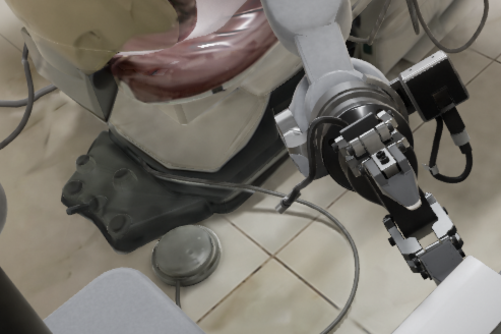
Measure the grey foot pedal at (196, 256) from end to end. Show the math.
True size ≈ 14.8 cm
Endpoints: (151, 256), (221, 256)
Size in pixels = 221 - 151 = 70 px
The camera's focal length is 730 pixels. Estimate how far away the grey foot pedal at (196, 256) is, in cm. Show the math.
Depth = focal length * true size / size in pixels = 730 * 14.8 / 70 = 154.3 cm
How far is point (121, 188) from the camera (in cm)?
160.8
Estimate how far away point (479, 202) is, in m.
1.521
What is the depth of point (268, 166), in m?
1.629
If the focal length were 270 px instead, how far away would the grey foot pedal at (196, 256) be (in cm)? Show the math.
Depth = focal length * true size / size in pixels = 270 * 14.8 / 70 = 57.1 cm
